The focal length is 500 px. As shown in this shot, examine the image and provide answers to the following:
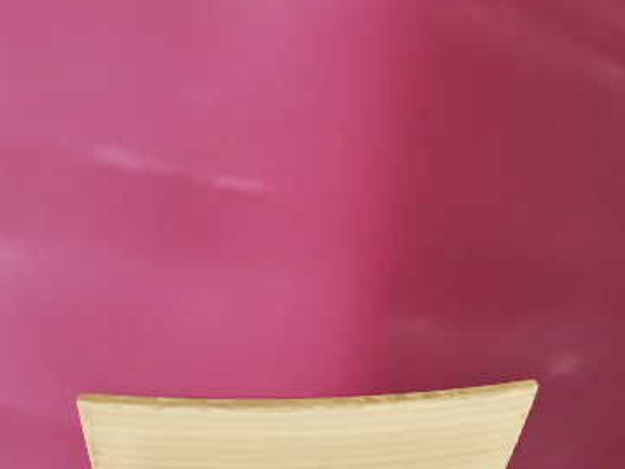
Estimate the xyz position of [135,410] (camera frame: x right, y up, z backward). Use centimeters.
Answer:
(-2.2, -2.3, -5.9)

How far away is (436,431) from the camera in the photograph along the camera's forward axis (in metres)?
0.068

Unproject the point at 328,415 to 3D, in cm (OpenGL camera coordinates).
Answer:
(0.3, -2.4, -6.3)

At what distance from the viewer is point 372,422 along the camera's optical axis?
0.065 metres

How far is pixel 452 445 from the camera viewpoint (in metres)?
0.069

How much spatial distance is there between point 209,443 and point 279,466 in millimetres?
11

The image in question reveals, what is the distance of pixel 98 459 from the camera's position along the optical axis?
62mm

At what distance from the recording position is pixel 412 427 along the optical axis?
67mm

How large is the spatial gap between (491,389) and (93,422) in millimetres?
56

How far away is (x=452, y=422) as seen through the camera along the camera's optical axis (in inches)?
2.66

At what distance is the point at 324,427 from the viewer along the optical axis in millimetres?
64

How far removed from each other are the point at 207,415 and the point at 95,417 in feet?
0.050

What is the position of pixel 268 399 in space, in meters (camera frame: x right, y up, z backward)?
(-0.005, -0.022, -0.063)

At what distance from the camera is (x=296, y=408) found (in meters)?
0.062

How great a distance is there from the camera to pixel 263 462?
0.065 meters

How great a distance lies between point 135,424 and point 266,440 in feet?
0.058
